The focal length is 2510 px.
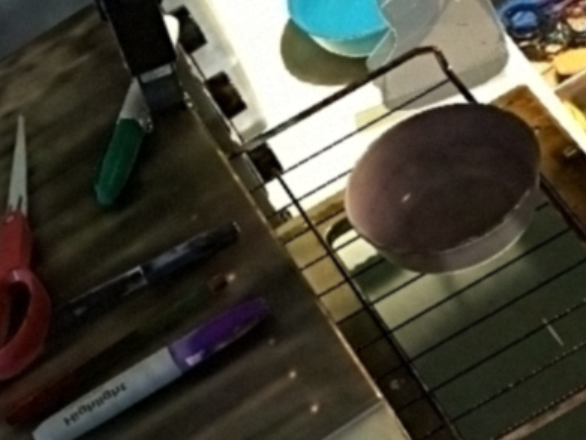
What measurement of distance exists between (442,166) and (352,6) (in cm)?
36.6

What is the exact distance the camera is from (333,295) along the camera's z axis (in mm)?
1547

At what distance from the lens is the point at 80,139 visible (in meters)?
1.449

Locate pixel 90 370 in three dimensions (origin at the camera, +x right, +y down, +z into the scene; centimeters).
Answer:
(-10.5, 7.9, 131.6)

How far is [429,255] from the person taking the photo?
1.394 metres

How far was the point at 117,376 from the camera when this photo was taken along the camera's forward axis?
1.291 m

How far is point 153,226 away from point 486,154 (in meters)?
0.216

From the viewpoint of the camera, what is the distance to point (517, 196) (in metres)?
1.446

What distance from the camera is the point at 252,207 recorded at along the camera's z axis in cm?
135.6

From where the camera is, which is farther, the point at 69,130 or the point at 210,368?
the point at 69,130

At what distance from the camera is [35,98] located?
149.1 cm

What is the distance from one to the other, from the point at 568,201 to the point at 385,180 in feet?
0.421

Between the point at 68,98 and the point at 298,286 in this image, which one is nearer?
the point at 298,286

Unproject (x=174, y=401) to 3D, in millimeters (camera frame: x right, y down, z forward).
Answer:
(-60, 93, 1283)

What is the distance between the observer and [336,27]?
1813 millimetres

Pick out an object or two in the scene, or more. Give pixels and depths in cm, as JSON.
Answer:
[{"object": "blue scissors", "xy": [514, 9], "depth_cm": 202.6}, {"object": "pink bowl", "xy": [418, 169], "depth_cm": 148.1}]

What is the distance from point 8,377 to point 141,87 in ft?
0.576
